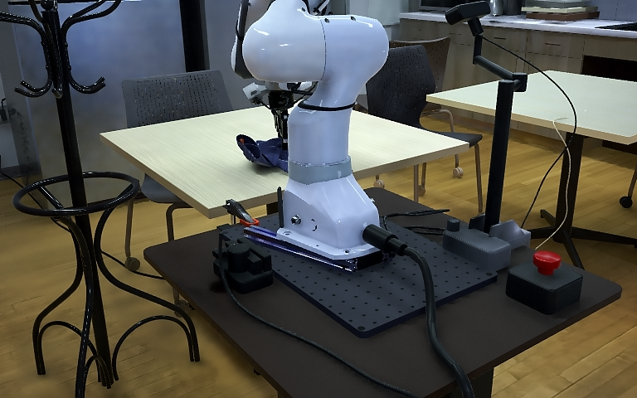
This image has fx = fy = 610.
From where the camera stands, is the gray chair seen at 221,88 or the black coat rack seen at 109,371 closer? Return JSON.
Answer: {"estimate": "black coat rack"}
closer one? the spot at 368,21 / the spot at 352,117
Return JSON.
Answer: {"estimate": "spot at 368,21"}
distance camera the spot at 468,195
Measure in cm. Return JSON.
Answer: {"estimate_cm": 347}
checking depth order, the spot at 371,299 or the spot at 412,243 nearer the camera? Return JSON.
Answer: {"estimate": "spot at 371,299"}
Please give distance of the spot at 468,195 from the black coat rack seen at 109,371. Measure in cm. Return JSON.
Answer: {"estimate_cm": 226}
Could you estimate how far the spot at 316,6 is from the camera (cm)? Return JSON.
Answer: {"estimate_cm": 109}
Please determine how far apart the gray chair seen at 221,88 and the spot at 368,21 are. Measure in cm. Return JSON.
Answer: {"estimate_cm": 162}
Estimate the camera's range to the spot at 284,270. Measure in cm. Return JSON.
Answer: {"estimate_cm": 106}
